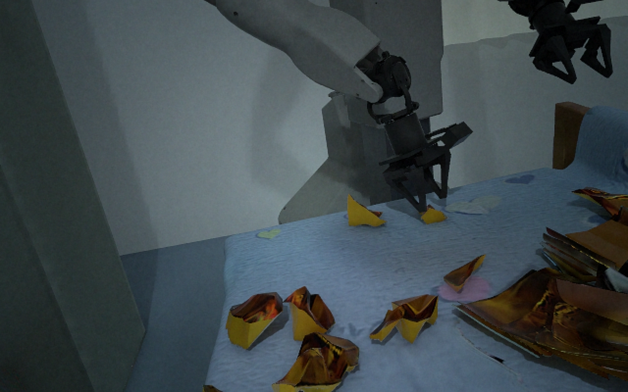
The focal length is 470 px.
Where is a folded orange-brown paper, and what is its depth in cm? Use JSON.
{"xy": [310, 321], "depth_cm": 54.3}
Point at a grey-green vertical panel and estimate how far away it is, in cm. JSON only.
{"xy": [40, 120], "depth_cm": 110.3}
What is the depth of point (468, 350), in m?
0.496
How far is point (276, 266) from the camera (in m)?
0.734
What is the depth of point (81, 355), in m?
1.095
